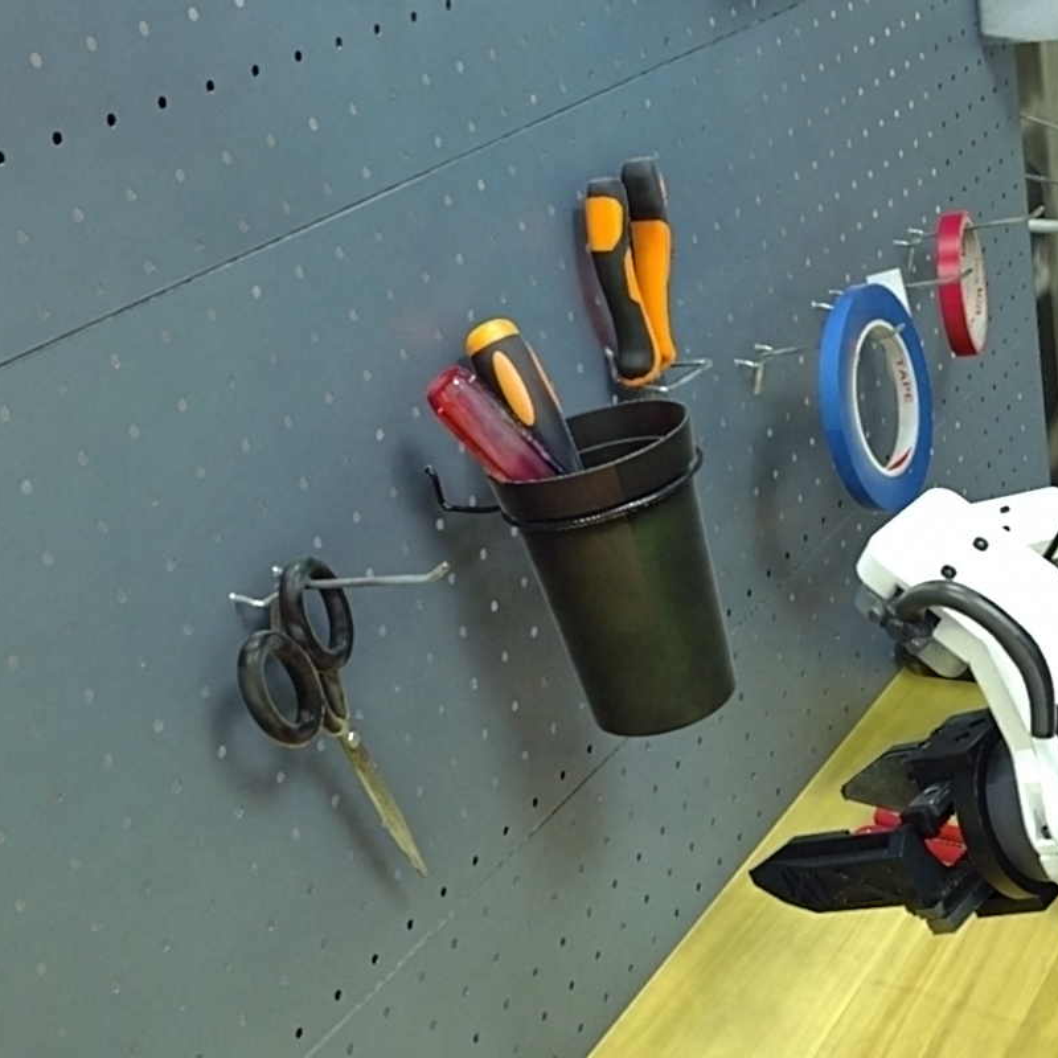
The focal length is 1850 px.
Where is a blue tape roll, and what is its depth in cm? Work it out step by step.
Pixel: (906, 470)
Edge pixels: (864, 284), (887, 513)
Apparent span = sqrt((887 - 864)^2 + (513 - 284)^2) = 230 px
True span: about 11.8 cm
Distance from the camera = focal length * true span / apparent span = 1850 * 11.8 / 230 = 94.9 cm
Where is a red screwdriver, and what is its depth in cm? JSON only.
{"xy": [451, 390], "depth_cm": 70.2}
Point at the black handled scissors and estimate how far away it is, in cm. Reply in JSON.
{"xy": [291, 648], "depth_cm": 65.2}
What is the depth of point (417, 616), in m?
0.76
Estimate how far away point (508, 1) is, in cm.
79.2
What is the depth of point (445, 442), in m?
0.77
